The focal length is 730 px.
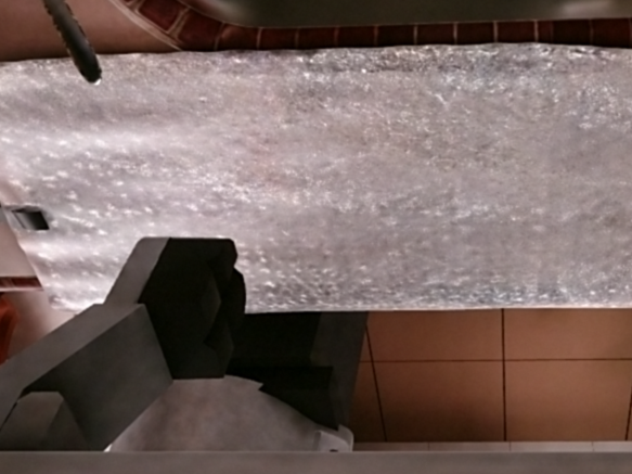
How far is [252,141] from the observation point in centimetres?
41.1

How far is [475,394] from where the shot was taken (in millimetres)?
1700

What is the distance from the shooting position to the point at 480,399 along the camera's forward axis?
1.709m

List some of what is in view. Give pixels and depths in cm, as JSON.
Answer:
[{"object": "metal utensil", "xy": [73, 33], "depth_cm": 33.7}]

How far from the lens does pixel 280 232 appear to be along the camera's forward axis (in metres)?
0.448

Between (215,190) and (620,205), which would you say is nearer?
(620,205)

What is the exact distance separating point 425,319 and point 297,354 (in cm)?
107.2

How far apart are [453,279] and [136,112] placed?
20.4cm

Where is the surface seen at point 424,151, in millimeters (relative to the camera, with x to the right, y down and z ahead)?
(59, -47, 393)

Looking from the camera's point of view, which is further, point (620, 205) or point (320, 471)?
point (620, 205)

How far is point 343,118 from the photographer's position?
390 millimetres

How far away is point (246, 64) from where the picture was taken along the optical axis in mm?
381

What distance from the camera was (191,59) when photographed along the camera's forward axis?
1.269ft

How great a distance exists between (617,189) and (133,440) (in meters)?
0.360

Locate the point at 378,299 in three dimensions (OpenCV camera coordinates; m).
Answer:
(0.041, 0.040, 0.469)

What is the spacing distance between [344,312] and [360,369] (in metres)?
1.099

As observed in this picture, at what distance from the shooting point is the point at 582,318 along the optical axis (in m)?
1.490

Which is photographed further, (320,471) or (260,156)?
(260,156)
